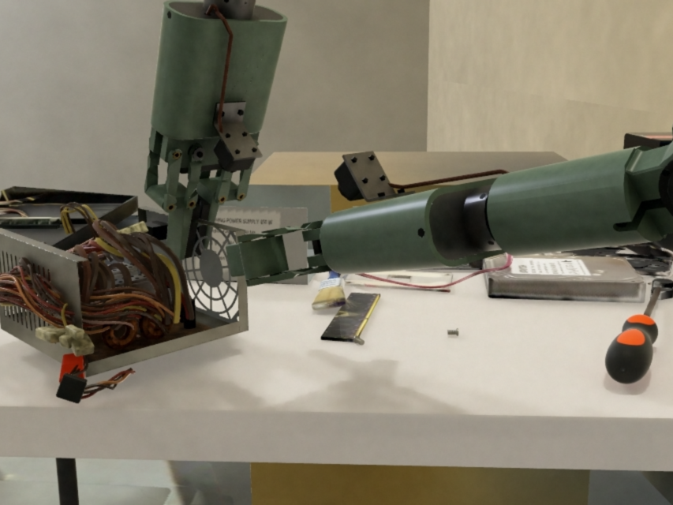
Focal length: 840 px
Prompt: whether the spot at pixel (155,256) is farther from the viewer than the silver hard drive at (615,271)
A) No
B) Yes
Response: A)

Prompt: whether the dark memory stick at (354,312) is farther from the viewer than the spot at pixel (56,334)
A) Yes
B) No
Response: A)

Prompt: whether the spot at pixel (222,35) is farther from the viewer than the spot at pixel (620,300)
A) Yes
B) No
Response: B)

